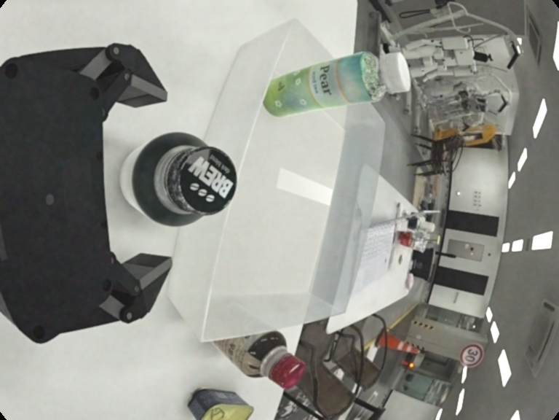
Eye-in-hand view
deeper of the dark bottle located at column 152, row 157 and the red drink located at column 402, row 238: red drink
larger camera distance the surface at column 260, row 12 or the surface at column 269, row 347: surface at column 260, row 12
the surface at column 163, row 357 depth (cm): 23.4
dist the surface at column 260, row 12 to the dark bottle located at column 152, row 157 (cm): 30.0
